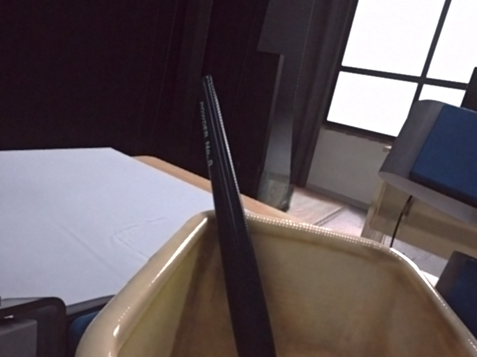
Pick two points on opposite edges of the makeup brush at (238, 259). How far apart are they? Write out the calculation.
True span ~ 1.1 cm
Opposite edges: (222, 263), (255, 256)
Span in pixels = sqrt((255 - 222)**2 + (263 - 256)**2) = 34 px
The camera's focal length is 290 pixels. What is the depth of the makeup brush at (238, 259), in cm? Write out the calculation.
Depth = focal length * true span / span in pixels = 290 * 1.1 / 34 = 9.4 cm
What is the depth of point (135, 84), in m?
1.30
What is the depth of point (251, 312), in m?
0.09
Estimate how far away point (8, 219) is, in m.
0.30
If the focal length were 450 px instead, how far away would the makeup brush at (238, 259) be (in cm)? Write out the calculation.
Depth = focal length * true span / span in pixels = 450 * 1.1 / 34 = 14.6 cm
